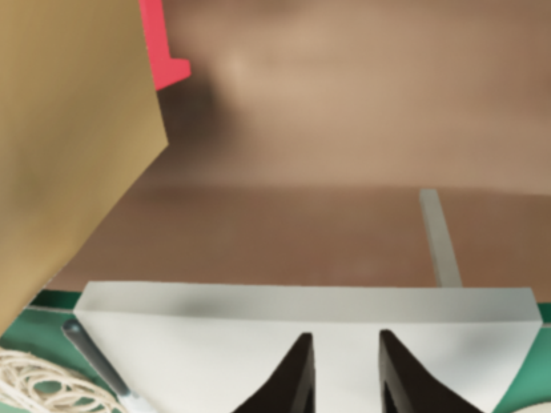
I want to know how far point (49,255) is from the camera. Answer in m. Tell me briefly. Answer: The photo places point (49,255) at a depth of 0.400 m.
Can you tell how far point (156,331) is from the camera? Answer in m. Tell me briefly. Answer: The depth at point (156,331) is 0.401 m.
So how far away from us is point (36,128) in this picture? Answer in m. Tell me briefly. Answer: Point (36,128) sits 0.367 m from the camera.
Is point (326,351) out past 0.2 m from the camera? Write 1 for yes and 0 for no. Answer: 1
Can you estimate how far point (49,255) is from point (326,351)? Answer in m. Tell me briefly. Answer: The distance separating point (326,351) and point (49,255) is roughly 0.318 m.
